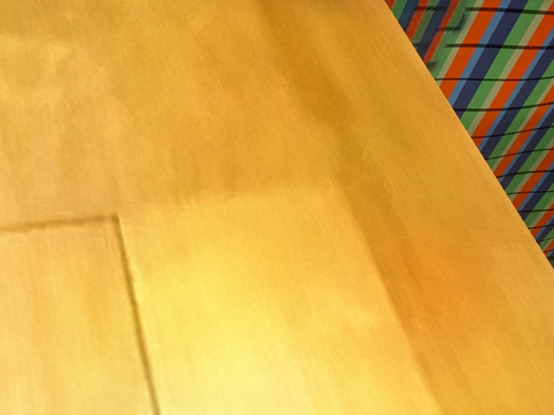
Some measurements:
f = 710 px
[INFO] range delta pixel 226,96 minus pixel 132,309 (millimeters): 67
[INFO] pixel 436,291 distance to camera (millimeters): 224
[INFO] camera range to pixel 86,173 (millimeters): 222
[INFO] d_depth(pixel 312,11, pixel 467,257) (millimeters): 74
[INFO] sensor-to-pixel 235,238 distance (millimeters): 219
